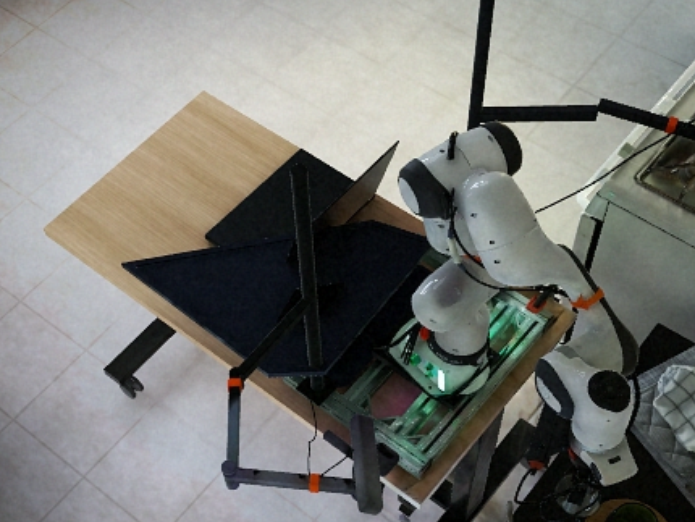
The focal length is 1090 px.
What distance is the grey pot holder at 684,464 from the camera at in m? Leave out the unit. Answer: 2.3
The surface at 608,390 and the grey pot holder at 684,464: distance in m? Leave out the unit. Answer: 0.7
I'd like the distance from the camera to the surface at 353,291. I need it in m. Leave out the unit. Answer: 2.4
please estimate depth for the surface at 487,291
I need it in m. Leave out the unit. Answer: 2.1
camera to the surface at 338,286 distance pls
I need it in m. Leave out the unit. Answer: 2.4
